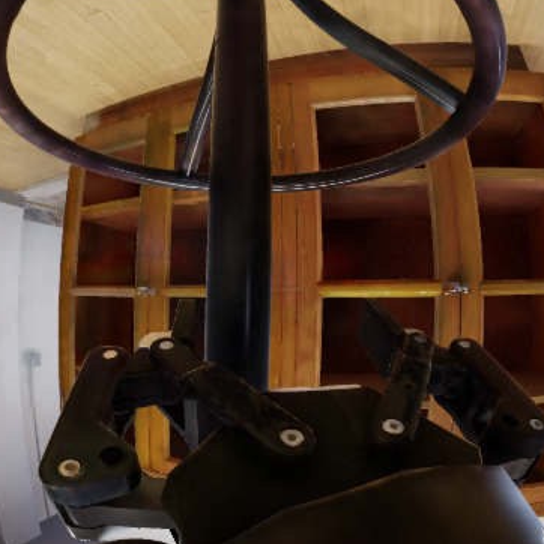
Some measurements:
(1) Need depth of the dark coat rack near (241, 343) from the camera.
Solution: 19 centimeters
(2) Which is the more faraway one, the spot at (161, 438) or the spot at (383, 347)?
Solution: The spot at (161, 438)
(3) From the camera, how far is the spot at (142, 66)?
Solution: 103 centimeters
